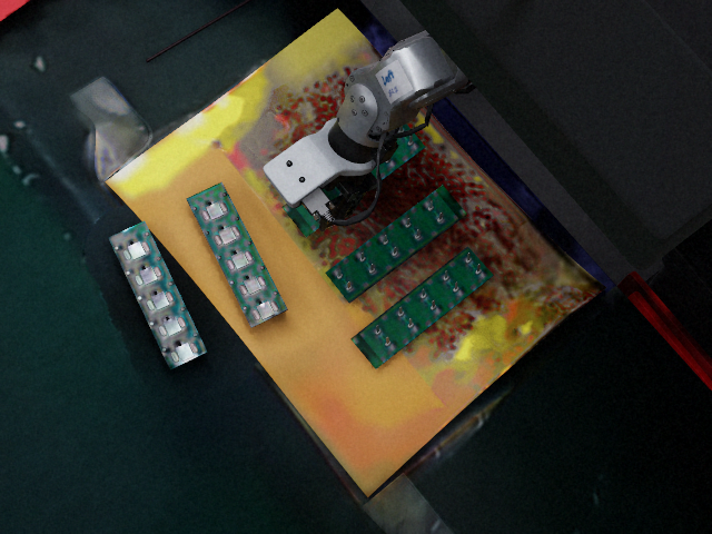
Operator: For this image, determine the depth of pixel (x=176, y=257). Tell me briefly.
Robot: Roughly 1.33 meters from the viewpoint.
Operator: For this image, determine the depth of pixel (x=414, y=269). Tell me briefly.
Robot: Roughly 1.31 meters from the viewpoint.
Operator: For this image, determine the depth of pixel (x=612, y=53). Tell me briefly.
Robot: Roughly 0.53 meters from the viewpoint.
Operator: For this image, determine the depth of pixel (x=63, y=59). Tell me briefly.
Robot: Roughly 1.39 meters from the viewpoint.
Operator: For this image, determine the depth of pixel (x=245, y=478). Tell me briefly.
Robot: Roughly 1.26 meters from the viewpoint.
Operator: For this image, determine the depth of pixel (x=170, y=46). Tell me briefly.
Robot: Roughly 1.40 meters from the viewpoint.
